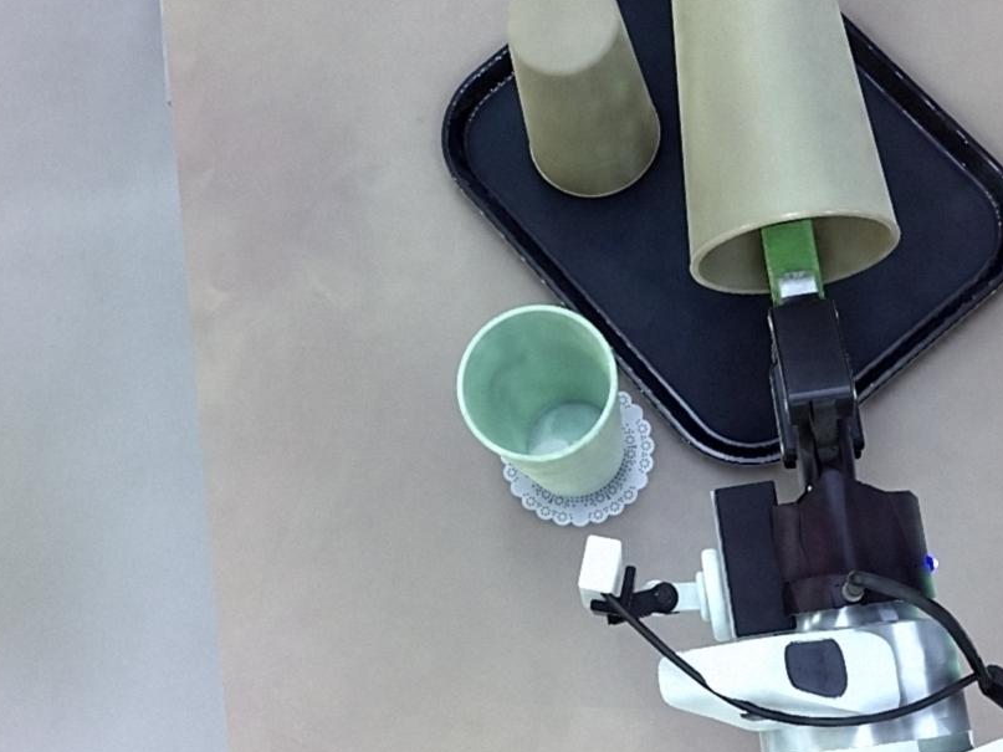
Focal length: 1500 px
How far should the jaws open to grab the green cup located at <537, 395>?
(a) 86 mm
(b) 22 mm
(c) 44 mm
a
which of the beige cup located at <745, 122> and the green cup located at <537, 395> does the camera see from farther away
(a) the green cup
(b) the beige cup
a
